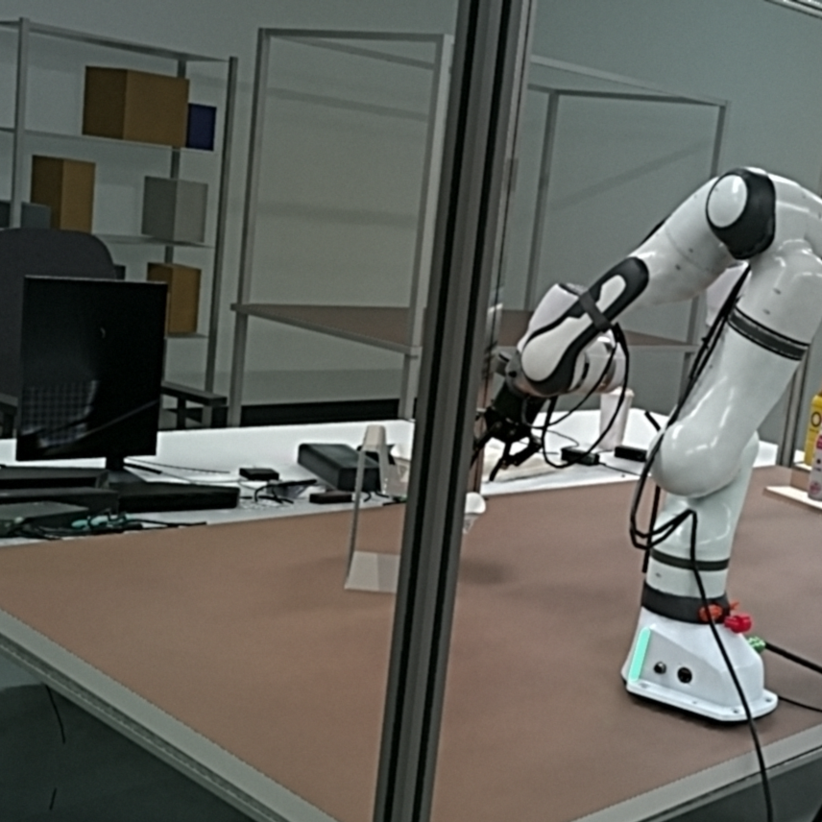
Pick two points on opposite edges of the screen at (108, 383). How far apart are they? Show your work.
Physical size ≈ 27.5 cm
Edges: (19, 379), (161, 386)
Size in pixels = sqrt((161 - 19)^2 + (386 - 379)^2) = 142 px
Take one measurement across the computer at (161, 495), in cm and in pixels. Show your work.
Physical size ≈ 23.8 cm
Edges: (118, 498), (240, 492)
Size in pixels = sqrt((240 - 118)^2 + (498 - 492)^2) = 122 px
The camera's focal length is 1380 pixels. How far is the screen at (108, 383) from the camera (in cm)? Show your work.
Depth = focal length * physical size / size in pixels = 1380 * 27.5 / 142 = 267.3 cm
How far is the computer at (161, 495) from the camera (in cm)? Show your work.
Depth = focal length * physical size / size in pixels = 1380 * 23.8 / 122 = 269.2 cm
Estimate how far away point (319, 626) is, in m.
2.06
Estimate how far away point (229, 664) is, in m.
1.86
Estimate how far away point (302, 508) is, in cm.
274.5
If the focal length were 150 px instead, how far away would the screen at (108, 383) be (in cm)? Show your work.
Depth = focal length * physical size / size in pixels = 150 * 27.5 / 142 = 29.0 cm
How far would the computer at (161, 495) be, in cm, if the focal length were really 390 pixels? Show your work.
Depth = focal length * physical size / size in pixels = 390 * 23.8 / 122 = 76.1 cm
